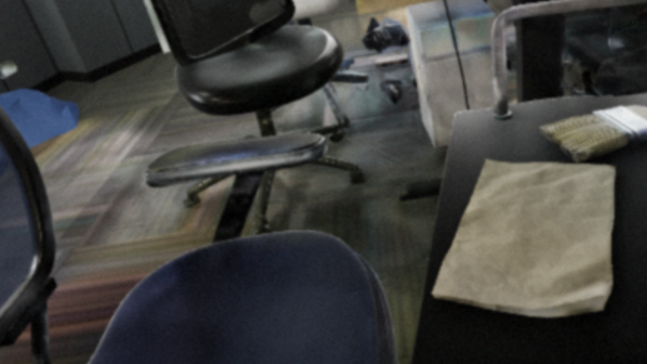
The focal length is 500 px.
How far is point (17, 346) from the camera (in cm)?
132.0
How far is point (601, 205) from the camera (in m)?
0.369
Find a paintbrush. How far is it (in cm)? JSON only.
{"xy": [612, 135], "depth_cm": 43.3}
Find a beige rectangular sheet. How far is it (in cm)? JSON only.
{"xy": [567, 210], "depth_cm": 37.1}
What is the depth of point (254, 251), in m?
0.717
